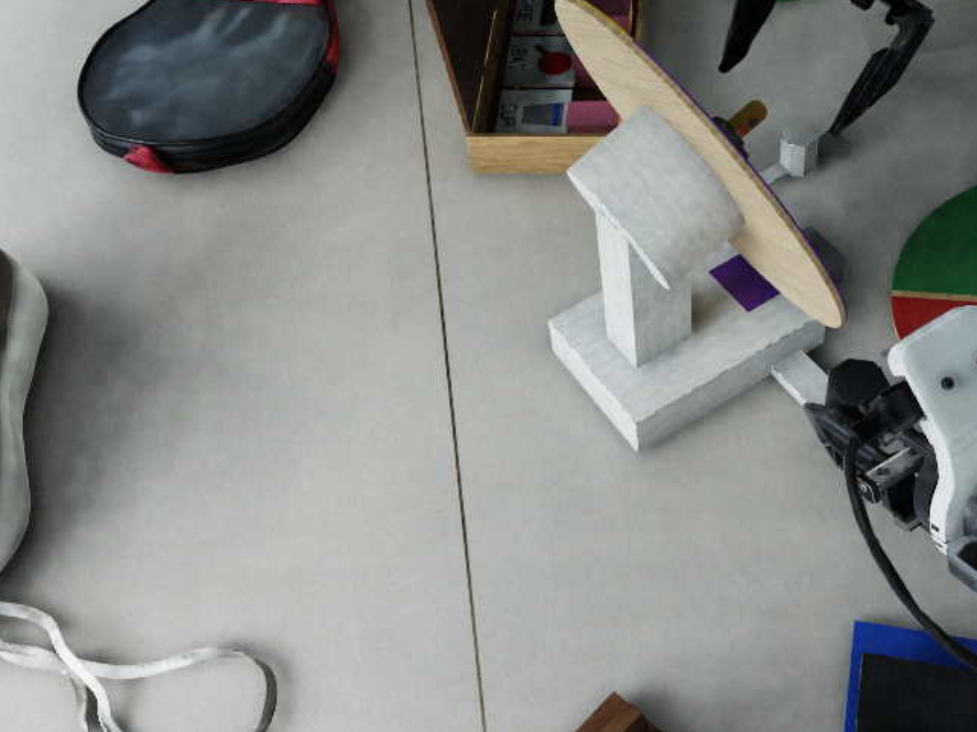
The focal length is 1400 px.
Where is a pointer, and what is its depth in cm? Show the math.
Pixel: (801, 160)
Edge pixels: (786, 126), (812, 171)
Size in the image = √((812 − 786)² + (171 − 126)²) = 52 px
Real size ≈ 3.3 cm
Distance = focal length × real size ÷ size in the image = 1400 × 3.3 ÷ 52 = 88.8 cm
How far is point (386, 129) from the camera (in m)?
0.923
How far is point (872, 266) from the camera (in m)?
0.799
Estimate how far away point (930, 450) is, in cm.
62.3
